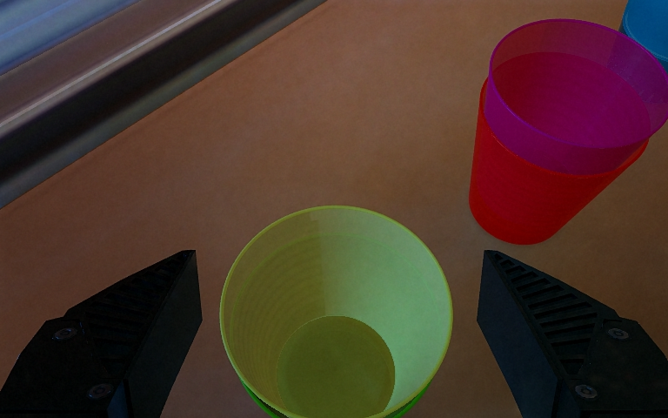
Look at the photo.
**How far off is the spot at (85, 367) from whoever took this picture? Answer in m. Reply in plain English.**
The camera is 0.127 m from the spot at (85, 367).

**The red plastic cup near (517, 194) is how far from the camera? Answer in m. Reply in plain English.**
Looks like 0.262 m.

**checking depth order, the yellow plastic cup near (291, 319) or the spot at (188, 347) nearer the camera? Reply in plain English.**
The spot at (188, 347) sits closer.

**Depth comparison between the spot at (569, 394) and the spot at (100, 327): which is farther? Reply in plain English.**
The spot at (100, 327) is deeper.

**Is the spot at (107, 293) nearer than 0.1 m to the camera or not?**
No.

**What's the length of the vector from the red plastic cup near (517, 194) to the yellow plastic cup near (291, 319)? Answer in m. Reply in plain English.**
The distance is about 0.121 m.

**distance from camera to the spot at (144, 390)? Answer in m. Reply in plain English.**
About 0.135 m from the camera.

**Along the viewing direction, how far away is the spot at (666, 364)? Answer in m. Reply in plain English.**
Around 0.128 m.

